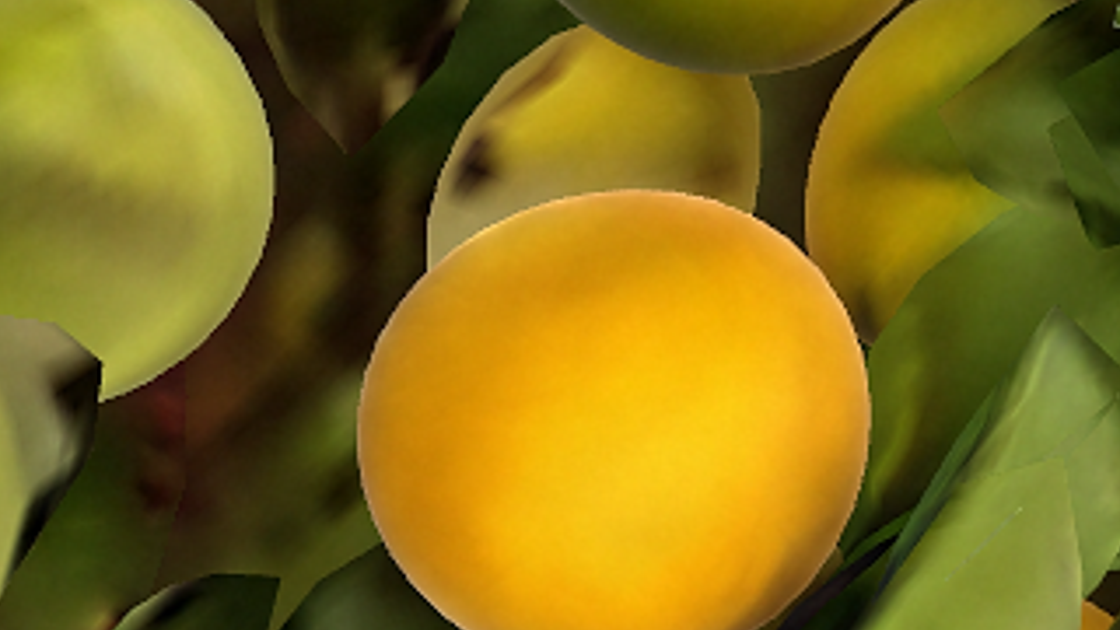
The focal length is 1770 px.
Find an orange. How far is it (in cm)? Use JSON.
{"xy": [624, 341], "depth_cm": 16.2}
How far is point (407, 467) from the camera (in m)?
0.169
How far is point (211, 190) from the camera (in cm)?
20.3
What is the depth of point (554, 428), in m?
0.161
